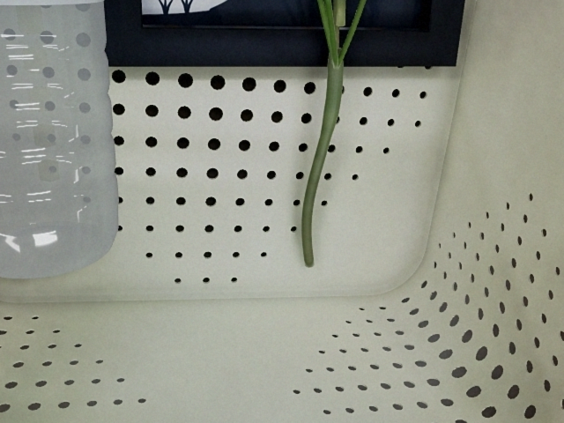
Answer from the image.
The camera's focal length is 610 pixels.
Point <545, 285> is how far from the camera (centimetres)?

about 23.4 cm

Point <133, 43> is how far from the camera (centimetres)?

about 24.2 cm

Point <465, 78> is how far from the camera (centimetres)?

about 28.6 cm

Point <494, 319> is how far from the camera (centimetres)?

about 26.5 cm

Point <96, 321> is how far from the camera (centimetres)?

about 28.1 cm

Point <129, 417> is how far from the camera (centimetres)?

about 23.1 cm

